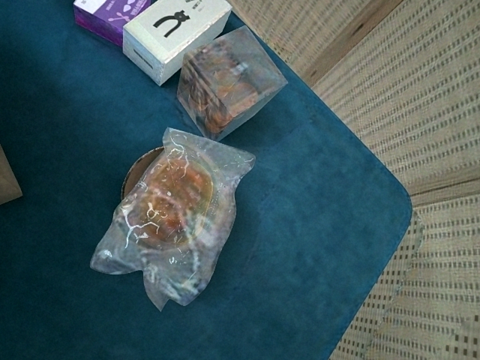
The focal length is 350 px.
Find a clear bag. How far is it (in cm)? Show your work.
Position in the image: (173, 211)
Endpoints: (144, 281), (214, 141)
Apparent span = sqrt((214 - 144)^2 + (281 - 141)^2) = 157 px
True span ≈ 15.9 cm
Depth = focal length * true span / apparent span = 350 * 15.9 / 157 = 35.4 cm
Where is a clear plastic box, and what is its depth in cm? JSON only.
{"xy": [203, 70], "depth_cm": 36.9}
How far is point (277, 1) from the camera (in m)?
1.184
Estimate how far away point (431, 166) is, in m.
0.854
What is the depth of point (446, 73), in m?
0.792
